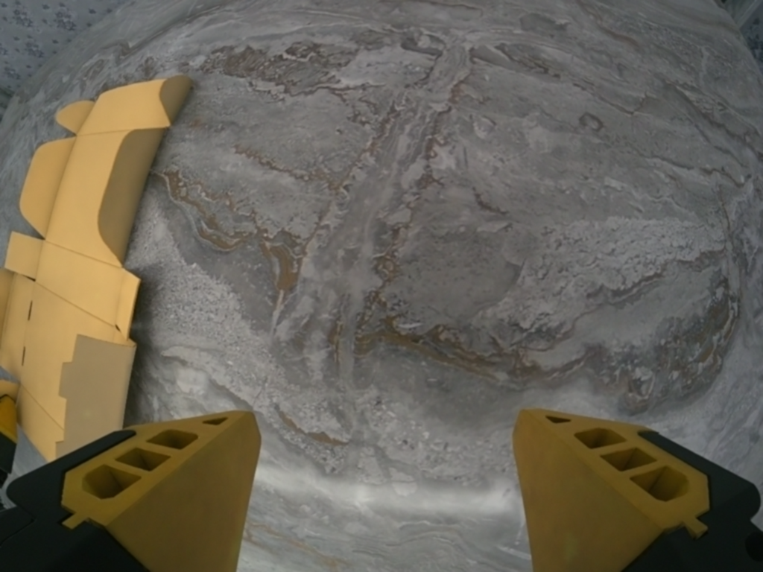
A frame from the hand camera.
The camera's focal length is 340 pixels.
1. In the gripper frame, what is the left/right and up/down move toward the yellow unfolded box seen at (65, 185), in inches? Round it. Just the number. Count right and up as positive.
(-11, 3)
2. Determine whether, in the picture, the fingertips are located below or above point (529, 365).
Below.
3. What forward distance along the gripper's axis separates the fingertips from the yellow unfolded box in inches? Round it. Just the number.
6
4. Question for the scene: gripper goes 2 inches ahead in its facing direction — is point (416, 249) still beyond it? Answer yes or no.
Yes.
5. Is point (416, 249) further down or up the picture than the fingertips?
Up.
